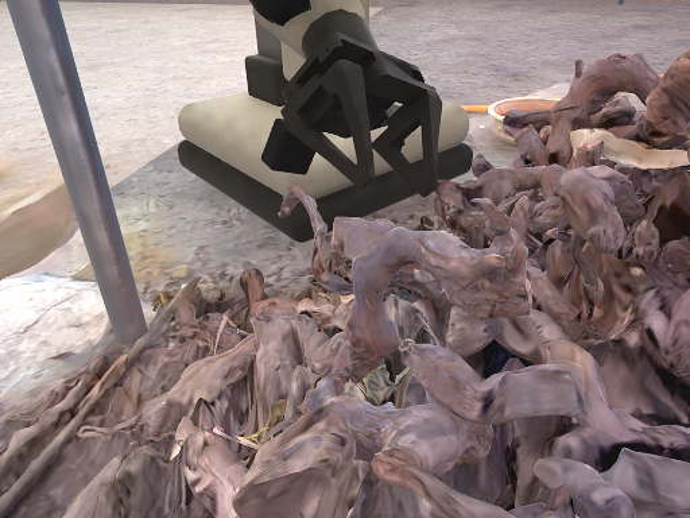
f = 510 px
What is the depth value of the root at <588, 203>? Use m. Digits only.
0.44
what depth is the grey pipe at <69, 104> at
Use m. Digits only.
0.53
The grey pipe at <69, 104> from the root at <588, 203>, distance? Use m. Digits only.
0.52
